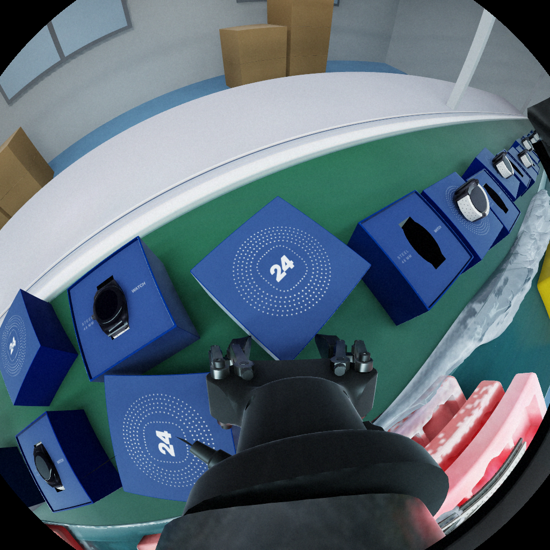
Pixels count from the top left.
Using depth, how far is the spot at pixel (377, 223) from the blue lid at (309, 268), in millimeters? Return JSON. -> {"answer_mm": 104}
distance from camera to the spot at pixel (200, 354), in millimeters? Return JSON. -> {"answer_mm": 255}
please estimate depth for the blue lid at (309, 268)
[millimeters] Return JSON. -> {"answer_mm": 214}
